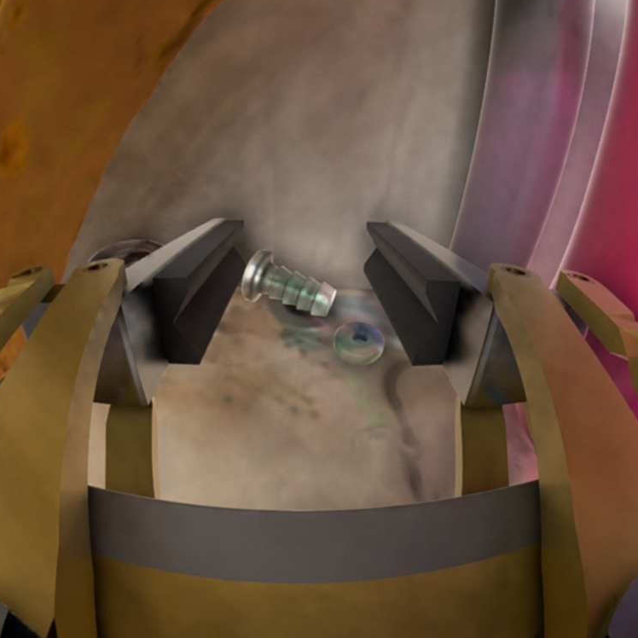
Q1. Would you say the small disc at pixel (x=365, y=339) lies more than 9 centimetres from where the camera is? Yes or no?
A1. yes

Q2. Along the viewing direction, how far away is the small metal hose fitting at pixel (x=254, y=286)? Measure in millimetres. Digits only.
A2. 128

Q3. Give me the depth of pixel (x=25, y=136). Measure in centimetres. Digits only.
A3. 3.5

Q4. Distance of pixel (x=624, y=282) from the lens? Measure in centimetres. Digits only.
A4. 5.0

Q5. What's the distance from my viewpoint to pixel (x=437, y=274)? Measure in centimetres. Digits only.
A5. 6.7

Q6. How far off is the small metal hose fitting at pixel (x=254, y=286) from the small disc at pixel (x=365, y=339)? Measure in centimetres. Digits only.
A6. 4.7

